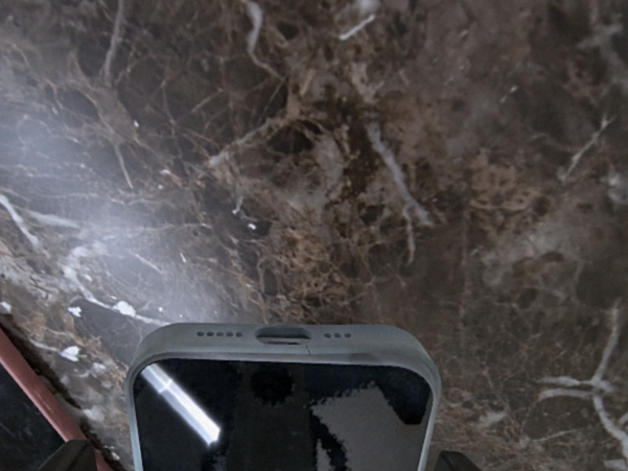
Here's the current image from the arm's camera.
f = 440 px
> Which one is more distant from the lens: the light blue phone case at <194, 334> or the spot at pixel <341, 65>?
the spot at pixel <341, 65>
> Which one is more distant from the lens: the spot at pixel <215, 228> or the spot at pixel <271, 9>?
the spot at pixel <215, 228>
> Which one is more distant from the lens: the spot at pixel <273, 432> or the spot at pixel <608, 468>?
the spot at pixel <608, 468>
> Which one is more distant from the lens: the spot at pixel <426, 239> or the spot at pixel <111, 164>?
the spot at pixel <426, 239>
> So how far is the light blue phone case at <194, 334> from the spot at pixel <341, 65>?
104mm
